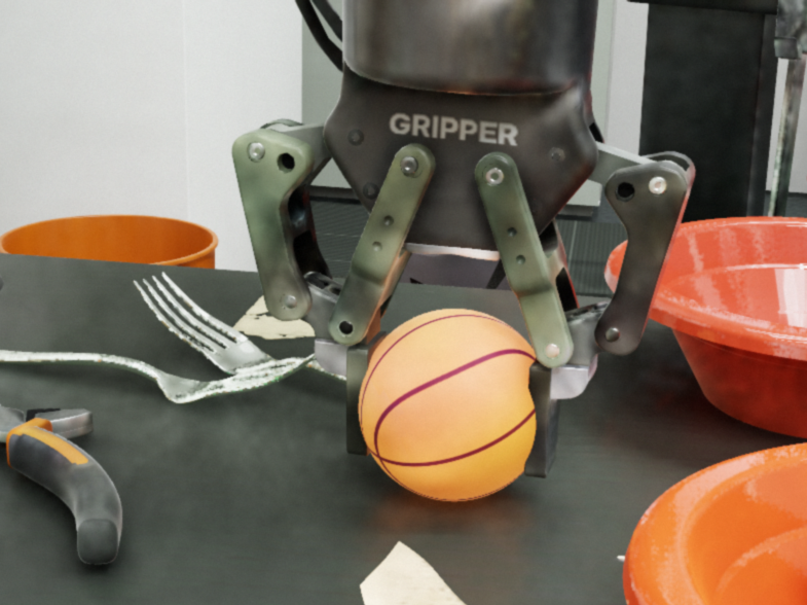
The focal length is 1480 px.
more distant: the silver fork at column 244, row 357 or the orange ball at column 474, row 424 ... The silver fork.
proximity winner the pliers at column 80, row 487 vs the fork at column 177, row 387 ... The pliers.
dist the orange ball at column 474, row 424 to the fork at column 177, row 387 ... 15.9 centimetres.
the orange ball at column 474, row 424 real width ... 5.5 centimetres.
spatial distance the pliers at column 80, row 487 to the silver fork at column 244, row 357 ... 15.7 centimetres.
